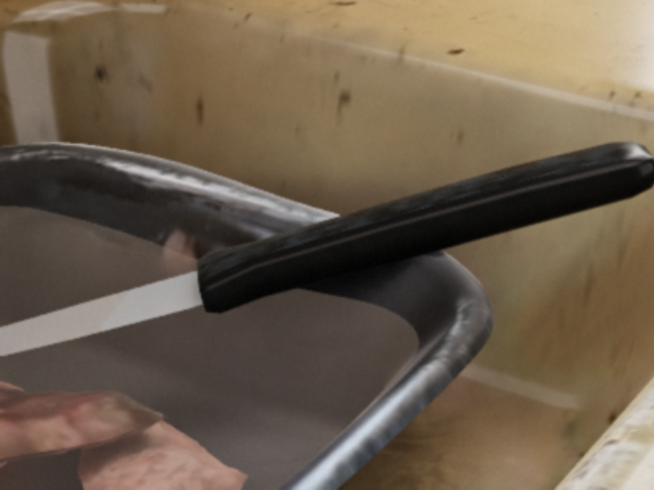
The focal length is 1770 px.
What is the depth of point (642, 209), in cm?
58.0
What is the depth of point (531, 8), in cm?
65.4
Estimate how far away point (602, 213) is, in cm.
58.7
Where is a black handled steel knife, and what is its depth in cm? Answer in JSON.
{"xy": [442, 225], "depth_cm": 54.3}
